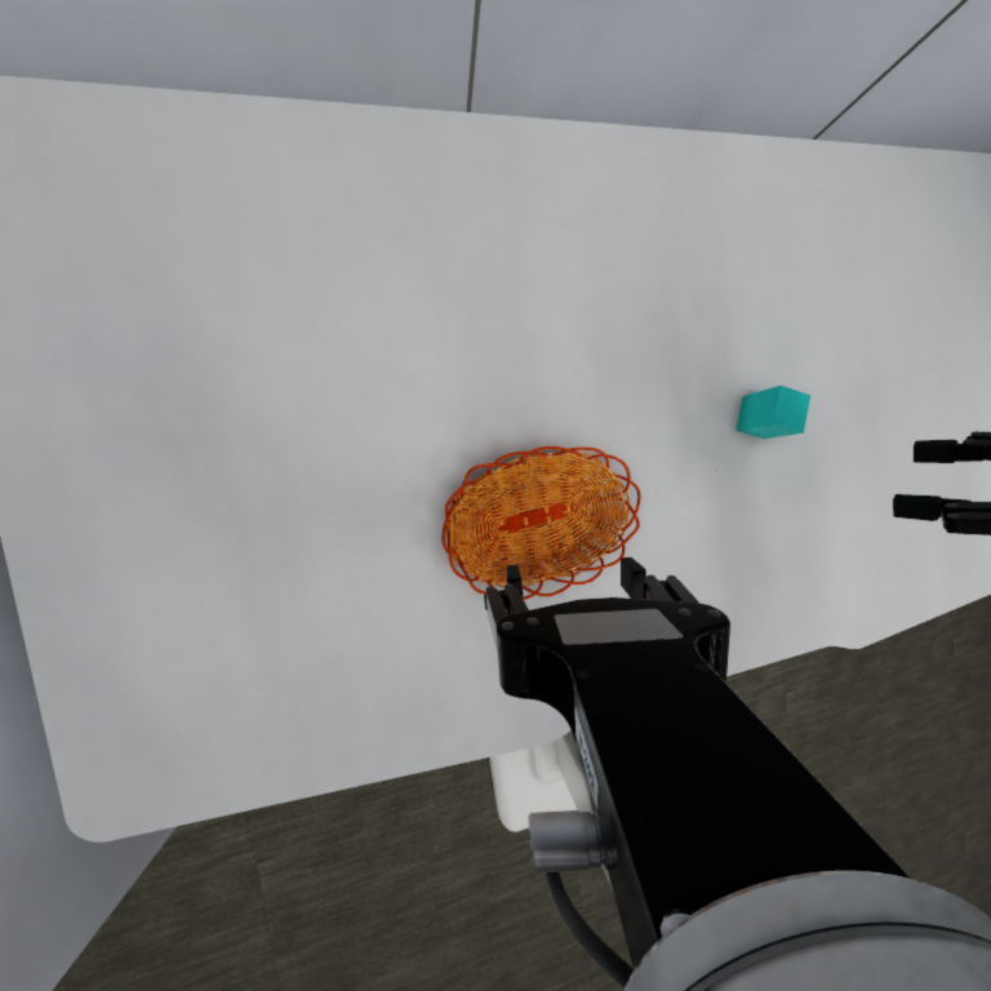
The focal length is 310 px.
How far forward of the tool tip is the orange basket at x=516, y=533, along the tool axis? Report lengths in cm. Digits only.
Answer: 10.7
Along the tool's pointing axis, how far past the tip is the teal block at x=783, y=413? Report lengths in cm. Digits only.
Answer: 14.2
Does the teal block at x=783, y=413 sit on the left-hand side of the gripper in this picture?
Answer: no
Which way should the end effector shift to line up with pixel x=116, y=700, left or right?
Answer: left
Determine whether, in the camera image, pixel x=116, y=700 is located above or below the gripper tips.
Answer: below
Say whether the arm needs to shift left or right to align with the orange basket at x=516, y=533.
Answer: left
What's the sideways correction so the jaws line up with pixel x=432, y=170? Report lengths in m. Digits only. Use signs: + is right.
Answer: -0.102
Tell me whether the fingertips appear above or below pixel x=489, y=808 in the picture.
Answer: above
